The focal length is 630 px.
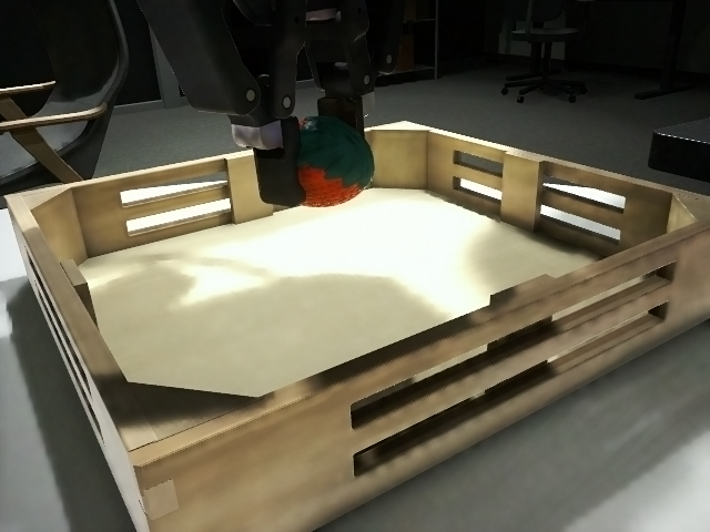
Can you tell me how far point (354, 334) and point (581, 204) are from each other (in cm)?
17.1

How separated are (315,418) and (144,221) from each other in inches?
13.36

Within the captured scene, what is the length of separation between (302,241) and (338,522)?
23.4 cm

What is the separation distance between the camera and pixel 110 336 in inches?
12.42

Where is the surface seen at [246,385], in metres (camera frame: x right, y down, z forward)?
(-0.047, 0.052, 0.273)

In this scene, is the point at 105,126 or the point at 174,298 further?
the point at 105,126

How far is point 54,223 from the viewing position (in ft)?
1.221

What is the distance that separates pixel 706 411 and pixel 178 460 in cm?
20.6

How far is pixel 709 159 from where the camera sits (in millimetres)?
594

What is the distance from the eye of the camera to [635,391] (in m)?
0.266

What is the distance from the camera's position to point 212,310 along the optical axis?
335 mm

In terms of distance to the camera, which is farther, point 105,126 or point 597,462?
point 105,126

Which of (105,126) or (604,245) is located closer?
(604,245)

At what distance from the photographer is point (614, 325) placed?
0.267 meters

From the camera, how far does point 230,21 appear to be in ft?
0.806

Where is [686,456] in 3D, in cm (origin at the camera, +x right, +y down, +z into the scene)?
(12.1, 7.0, 23.0)

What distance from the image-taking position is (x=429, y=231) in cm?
42.5
